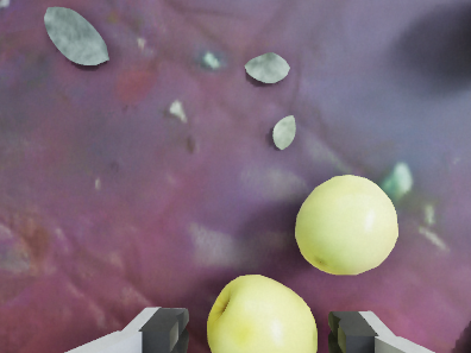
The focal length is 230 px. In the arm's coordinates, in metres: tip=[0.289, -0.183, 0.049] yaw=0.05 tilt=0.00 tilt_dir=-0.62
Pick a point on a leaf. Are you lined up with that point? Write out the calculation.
Leaf: pixel (68, 31)
Where the gripper would land: (258, 308)
Error right in the image ≈ -0.086 m
Error up in the image ≈ 0.122 m
Image right, in the arm's axes = (cos(yaw), sin(yaw)) = (cos(0.05), sin(0.05)) = (0.999, 0.050)
Image up, in the arm's axes = (-sin(yaw), cos(yaw)) = (-0.050, 0.999)
Move = error right × image right + error up × image up = -0.086 × (0.999, 0.050) + 0.122 × (-0.050, 0.999) = (-0.092, 0.118) m
Target = tip + move = (0.289, -0.183) + (-0.092, 0.118) = (0.197, -0.065) m
Distance to move = √((-0.092)² + 0.118²) = 0.150 m
Lined up (within 0.02 m)? 0.150 ≥ 0.02, so no
